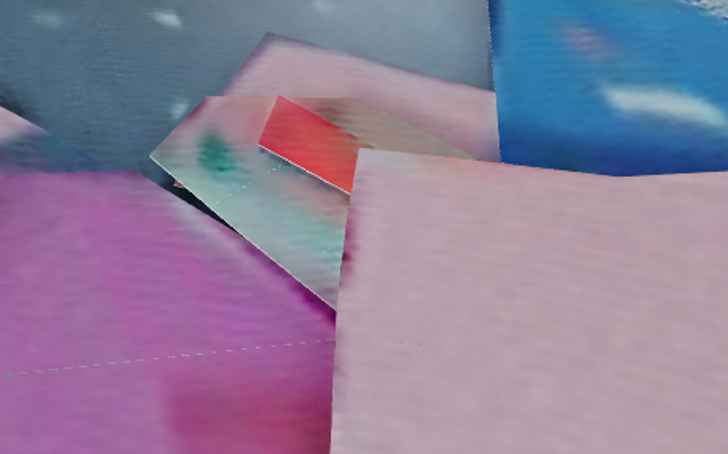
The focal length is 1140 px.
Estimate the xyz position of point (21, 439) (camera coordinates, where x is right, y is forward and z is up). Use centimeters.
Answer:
(-5.6, 19.0, -3.5)

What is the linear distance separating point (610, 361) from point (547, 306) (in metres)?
0.016

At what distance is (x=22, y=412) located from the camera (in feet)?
0.638

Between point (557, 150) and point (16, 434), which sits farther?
point (557, 150)

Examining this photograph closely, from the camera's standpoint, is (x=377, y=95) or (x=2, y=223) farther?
(x=377, y=95)

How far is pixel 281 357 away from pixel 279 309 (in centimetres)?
1.3

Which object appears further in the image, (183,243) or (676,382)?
(183,243)

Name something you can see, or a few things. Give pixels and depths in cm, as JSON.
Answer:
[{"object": "red paper scrap", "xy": [295, 122], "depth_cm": 26.5}]

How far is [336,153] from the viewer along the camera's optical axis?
254mm

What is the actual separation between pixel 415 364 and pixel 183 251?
0.065 m

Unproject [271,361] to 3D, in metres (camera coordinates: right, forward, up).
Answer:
(-0.016, 0.205, -0.024)

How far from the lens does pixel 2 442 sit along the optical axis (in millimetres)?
189

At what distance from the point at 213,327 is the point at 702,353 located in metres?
0.087

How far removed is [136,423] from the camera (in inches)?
7.61

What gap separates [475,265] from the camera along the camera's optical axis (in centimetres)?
20.9

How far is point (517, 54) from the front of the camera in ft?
0.954

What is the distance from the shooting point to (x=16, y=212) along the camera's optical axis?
0.784 ft

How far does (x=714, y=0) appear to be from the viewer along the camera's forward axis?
0.304m
